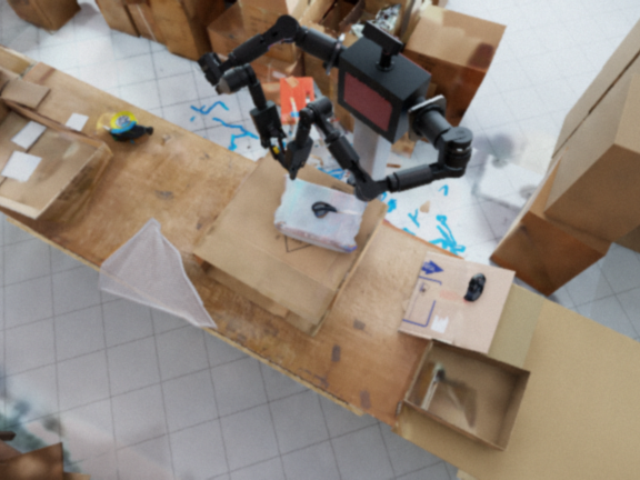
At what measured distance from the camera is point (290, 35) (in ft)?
5.533

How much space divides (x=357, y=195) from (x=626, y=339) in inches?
55.97

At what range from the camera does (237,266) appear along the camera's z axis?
175.2 centimetres

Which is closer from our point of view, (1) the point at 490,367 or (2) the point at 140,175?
(1) the point at 490,367

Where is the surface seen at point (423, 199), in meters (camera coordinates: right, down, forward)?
(0.765, -0.299, 3.208)

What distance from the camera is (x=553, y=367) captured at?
187.1 cm

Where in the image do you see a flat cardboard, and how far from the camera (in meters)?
[437, 317], 1.900 meters

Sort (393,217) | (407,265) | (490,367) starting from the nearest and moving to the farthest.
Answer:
(490,367), (407,265), (393,217)

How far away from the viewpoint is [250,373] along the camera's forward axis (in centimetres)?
273.5

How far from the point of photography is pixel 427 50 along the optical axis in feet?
8.876

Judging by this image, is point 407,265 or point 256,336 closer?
point 256,336

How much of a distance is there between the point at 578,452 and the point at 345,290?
1.149 m

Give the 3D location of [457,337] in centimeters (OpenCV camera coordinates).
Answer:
(57.6, 40.6, 182.6)

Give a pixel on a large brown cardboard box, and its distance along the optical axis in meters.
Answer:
(260,253), 1.771 meters

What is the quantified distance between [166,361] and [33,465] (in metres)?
0.801

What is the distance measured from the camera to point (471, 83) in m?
2.731

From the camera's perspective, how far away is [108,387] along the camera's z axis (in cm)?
271.5

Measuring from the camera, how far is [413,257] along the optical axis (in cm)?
207.8

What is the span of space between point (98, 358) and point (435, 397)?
2089 mm
